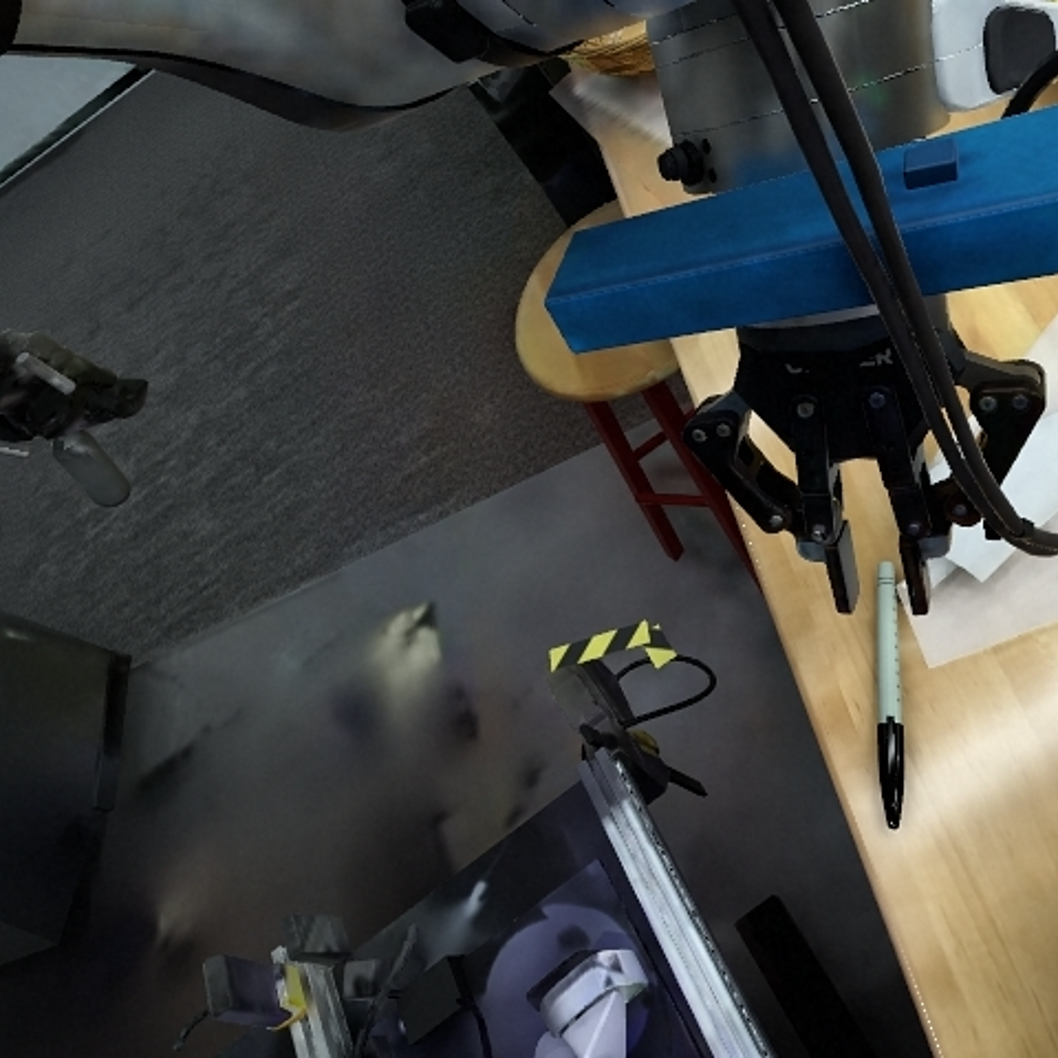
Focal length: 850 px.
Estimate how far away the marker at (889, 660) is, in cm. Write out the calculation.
Actual size ≈ 8.5 cm
Edge pixels: (889, 562), (889, 716)
Size in pixels = 716 − 562 = 154 px
Depth = focal length × actual size ÷ size in pixels = 850 × 8.5 ÷ 154 = 46.9 cm
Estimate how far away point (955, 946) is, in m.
0.384
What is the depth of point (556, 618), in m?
1.680
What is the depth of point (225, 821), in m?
1.807
